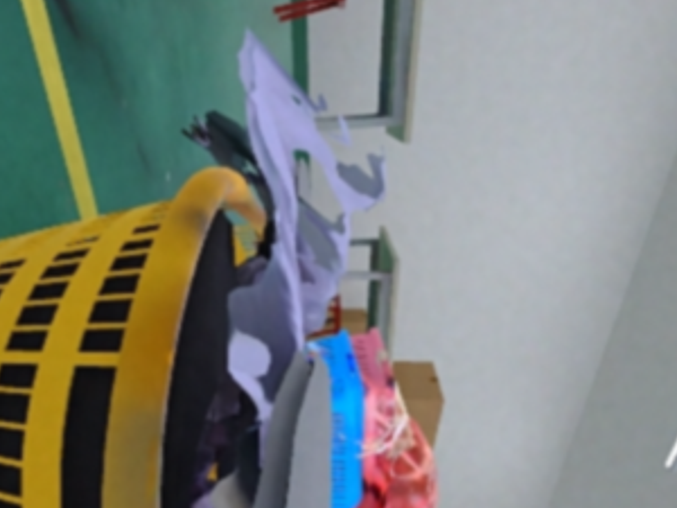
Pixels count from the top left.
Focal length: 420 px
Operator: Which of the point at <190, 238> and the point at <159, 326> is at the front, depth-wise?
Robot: The point at <159, 326>.
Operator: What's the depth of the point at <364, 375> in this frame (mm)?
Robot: Approx. 959 mm.
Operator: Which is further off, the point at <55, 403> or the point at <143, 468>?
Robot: The point at <55, 403>.
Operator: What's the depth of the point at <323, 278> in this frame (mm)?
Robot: Approx. 338 mm.
